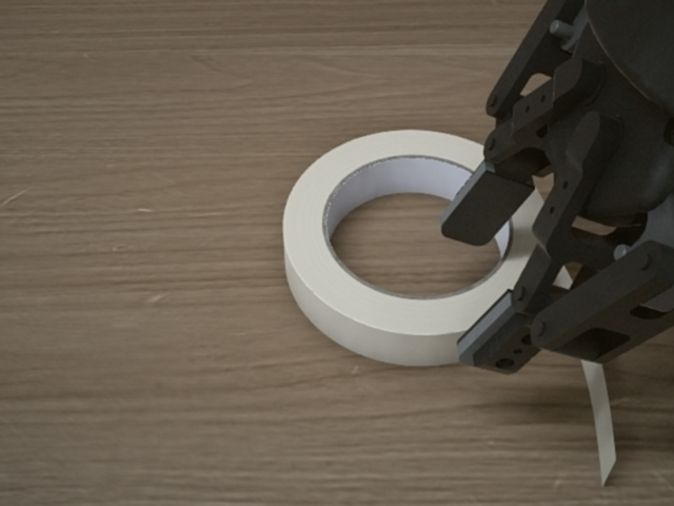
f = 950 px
Q1. How far does the camera sit from point (83,142), in millimeters?
A1. roughly 475 millimetres

Q2. What's the depth of point (32,42) in this frame, in millimeters?
A2. roughly 524 millimetres

Q3. is point (645,65) more distant from the lens than point (515,183)
A3. nope

Q4. Of the two, point (162,461) and point (340,104), which one is farther back?
A4. point (340,104)

Q5. Point (498,164) is how far from the camera, in millimeters?
A5. roughly 355 millimetres

Q6. what is distance between point (645,65) and point (340,104)
(in millimeters)
A6. roughly 257 millimetres

